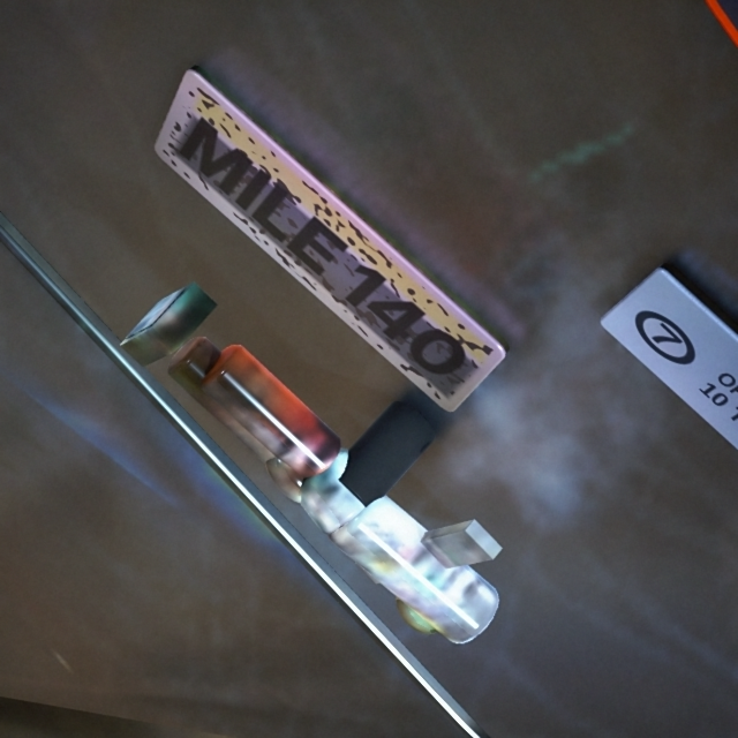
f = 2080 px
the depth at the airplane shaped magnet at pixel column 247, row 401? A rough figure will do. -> 18 inches
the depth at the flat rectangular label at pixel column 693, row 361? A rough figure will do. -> 14 inches
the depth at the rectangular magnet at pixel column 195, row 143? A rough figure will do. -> 17 inches
